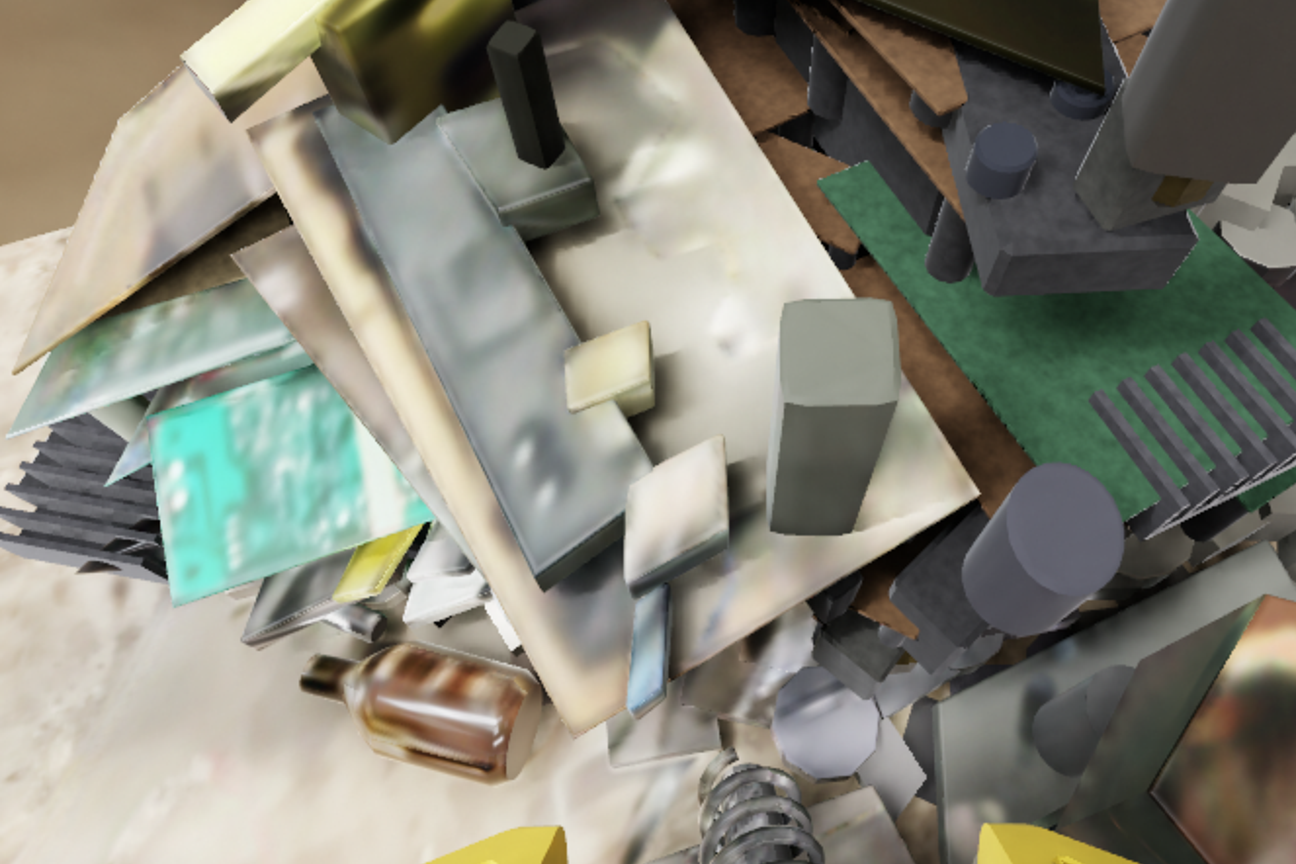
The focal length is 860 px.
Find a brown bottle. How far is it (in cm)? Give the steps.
Pixel: (470, 712)
Opposite edges: (303, 672), (535, 735)
Size in pixels = sqrt((535 - 303)^2 + (735 - 672)^2) = 240 px
Actual size: about 6.3 cm
Depth = focal length * actual size / size in pixels = 860 * 6.3 / 240 = 22.6 cm
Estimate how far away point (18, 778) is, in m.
0.229
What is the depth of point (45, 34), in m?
0.269
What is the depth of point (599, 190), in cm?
18.6
